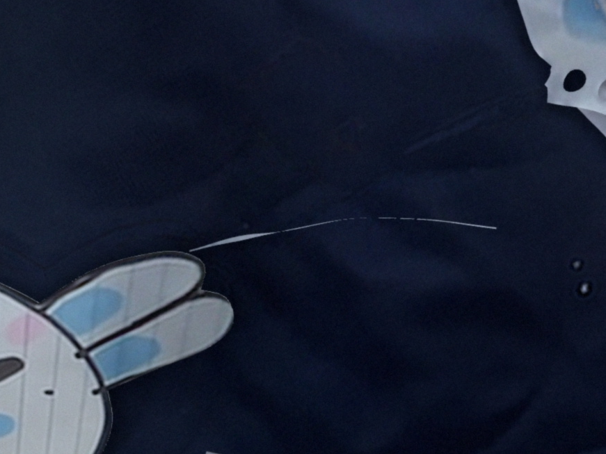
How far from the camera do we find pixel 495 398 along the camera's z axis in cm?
15.7

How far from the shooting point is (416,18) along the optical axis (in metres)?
0.141

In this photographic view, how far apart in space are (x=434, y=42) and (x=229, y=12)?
0.159ft

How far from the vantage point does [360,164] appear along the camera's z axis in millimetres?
146

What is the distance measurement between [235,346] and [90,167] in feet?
0.191

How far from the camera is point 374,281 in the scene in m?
0.151

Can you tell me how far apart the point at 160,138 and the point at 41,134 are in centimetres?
2.9

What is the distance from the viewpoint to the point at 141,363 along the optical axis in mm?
139

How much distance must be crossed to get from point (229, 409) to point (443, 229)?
0.239 feet

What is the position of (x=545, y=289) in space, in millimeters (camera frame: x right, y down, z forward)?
(61, 16, 153)

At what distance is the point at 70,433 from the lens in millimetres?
145

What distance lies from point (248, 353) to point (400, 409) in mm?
43

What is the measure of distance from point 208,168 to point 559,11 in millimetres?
87

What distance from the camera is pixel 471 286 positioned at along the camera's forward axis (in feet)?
0.499

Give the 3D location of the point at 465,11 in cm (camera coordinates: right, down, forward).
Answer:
(3.7, -5.0, 14.1)

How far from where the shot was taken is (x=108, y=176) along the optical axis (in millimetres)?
145

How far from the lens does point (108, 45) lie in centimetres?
14.0

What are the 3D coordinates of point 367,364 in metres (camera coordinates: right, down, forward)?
(0.017, 0.036, 0.155)
